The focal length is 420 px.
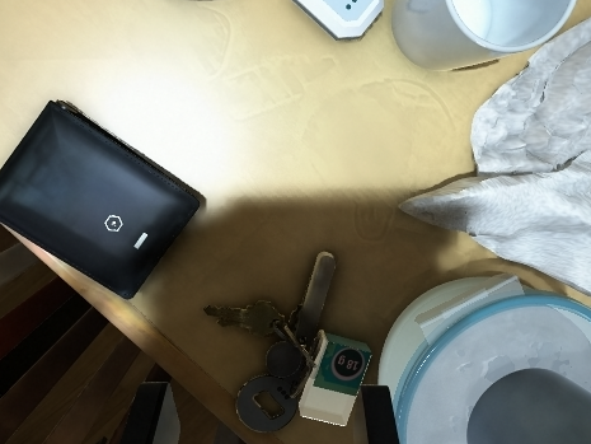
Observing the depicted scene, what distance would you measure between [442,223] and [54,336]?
0.607 metres

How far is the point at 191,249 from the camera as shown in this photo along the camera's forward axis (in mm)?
304

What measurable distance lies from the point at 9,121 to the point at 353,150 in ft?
0.769

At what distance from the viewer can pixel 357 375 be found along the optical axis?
326 mm

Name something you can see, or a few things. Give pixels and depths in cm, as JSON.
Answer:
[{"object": "black wallet", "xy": [113, 222], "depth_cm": 27.5}, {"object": "keys", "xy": [287, 354], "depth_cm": 32.0}, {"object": "towel", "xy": [586, 112], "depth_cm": 28.0}]

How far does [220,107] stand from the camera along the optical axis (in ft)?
0.937

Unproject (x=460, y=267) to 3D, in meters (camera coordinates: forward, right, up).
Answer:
(0.335, 0.129, -0.035)

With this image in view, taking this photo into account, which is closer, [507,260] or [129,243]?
[129,243]

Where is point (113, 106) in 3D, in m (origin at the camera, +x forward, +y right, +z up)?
(0.276, -0.123, 0.078)

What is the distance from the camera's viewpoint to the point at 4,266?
0.350 meters

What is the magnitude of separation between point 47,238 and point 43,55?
0.392 feet

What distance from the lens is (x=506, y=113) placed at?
31.1cm

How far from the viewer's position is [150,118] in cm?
28.1

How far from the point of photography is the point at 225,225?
0.995ft

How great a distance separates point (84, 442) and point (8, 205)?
113.4cm

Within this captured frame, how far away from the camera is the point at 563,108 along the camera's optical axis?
0.940ft

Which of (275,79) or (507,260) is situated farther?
(507,260)
